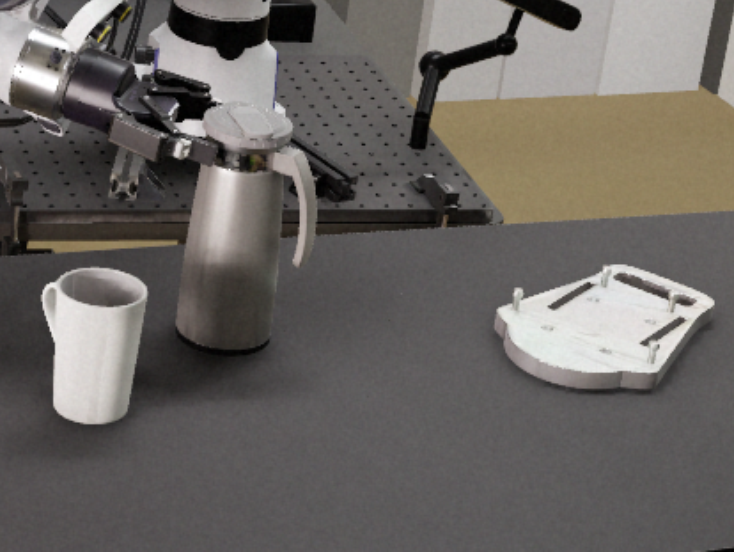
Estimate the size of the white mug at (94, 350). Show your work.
Actual span: about 14.5 cm
Edge pixels: (94, 268), (94, 423)
Span in pixels = 423 - 268 = 155 px
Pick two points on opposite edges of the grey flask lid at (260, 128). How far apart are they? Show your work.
Actual span: about 8.8 cm
Edge pixels: (204, 117), (292, 134)
Span in pixels = sqrt((292 - 204)^2 + (134 - 117)^2) = 90 px
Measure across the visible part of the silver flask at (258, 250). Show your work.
Actual span: about 12.3 cm
Edge pixels: (186, 239), (308, 259)
Span in pixels = sqrt((308 - 186)^2 + (259 - 239)^2) = 124 px
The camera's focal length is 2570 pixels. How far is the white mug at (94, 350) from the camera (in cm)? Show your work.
Distance from the camera = focal length * actual span / span in pixels = 2570 * 14.5 / 155 = 240.4 cm
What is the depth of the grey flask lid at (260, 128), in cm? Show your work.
Distance from the camera = focal length * actual span / span in pixels = 2570 * 8.8 / 90 = 251.3 cm
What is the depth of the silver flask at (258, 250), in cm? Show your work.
Distance from the camera = focal length * actual span / span in pixels = 2570 * 12.3 / 124 = 254.9 cm
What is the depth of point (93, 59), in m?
2.499
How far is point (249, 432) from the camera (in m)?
2.412
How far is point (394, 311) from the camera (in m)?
2.691
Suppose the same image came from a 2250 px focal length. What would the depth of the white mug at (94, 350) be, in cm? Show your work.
Distance from the camera = focal length * actual span / span in pixels = 2250 * 14.5 / 155 = 210.5 cm
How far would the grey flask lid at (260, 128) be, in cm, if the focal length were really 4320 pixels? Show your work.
Distance from the camera = focal length * actual span / span in pixels = 4320 * 8.8 / 90 = 422.4 cm
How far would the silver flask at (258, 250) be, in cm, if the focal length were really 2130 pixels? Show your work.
Distance from the camera = focal length * actual span / span in pixels = 2130 * 12.3 / 124 = 211.3 cm
